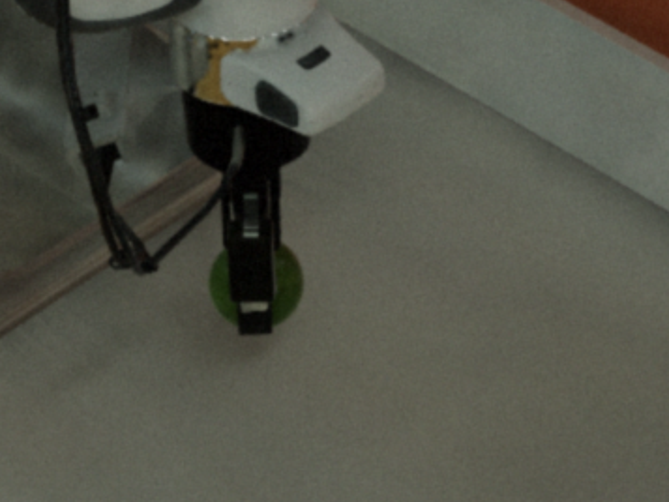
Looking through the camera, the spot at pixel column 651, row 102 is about 2.1 m away.
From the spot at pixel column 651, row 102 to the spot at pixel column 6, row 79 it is 0.5 m.
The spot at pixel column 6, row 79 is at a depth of 2.2 m.
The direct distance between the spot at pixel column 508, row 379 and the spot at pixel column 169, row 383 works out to 0.2 m.
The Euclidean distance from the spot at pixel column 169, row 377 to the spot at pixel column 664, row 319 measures 0.4 m.
